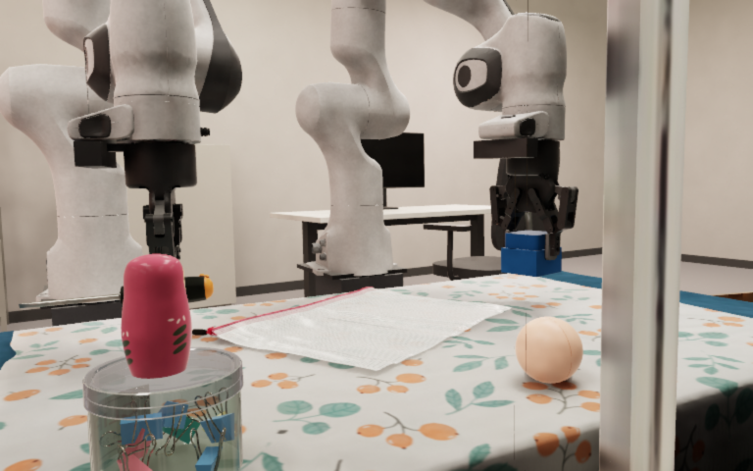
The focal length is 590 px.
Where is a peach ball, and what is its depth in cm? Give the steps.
Location: (561, 360)
Edges: (526, 372), (572, 326)
Apparent size = sqrt((572 - 526)^2 + (372 - 326)^2) = 65 px
Actual size ≈ 5.9 cm
Depth = focal length * actual size / apparent size = 590 * 5.9 / 65 = 53.6 cm
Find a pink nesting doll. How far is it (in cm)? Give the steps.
Location: (169, 344)
Edges: (156, 254), (156, 377)
Apparent size = 377 - 254 = 123 px
Actual size ≈ 7.5 cm
Depth = focal length * actual size / apparent size = 590 * 7.5 / 123 = 36.0 cm
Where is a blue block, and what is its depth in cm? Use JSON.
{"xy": [525, 255], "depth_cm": 84.7}
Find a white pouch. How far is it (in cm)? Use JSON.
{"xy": [323, 325], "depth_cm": 76.0}
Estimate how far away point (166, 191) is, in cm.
62.5
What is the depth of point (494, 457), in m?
0.41
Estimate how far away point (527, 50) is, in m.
0.81
